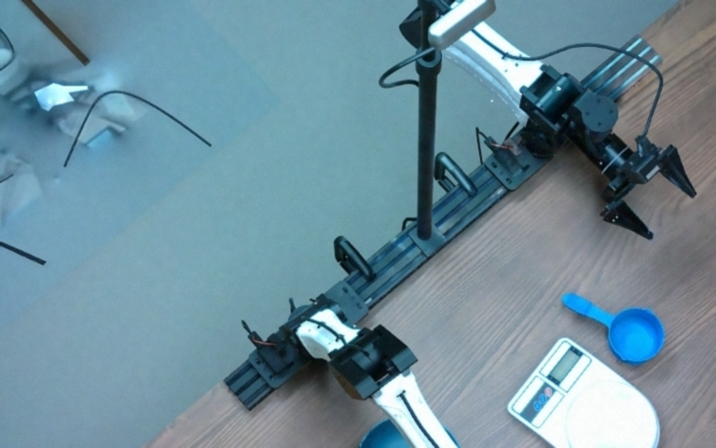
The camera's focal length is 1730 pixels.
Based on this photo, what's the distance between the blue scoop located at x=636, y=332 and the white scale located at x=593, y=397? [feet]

around 0.5 ft

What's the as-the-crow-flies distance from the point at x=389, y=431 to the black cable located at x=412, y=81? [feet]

around 2.3 ft

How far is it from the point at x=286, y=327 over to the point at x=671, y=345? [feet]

around 2.0 ft

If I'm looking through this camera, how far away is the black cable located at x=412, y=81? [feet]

around 7.2 ft

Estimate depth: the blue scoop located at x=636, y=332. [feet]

around 9.0 ft

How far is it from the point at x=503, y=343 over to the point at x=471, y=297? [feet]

around 0.3 ft

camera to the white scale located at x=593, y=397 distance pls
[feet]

around 8.8 ft

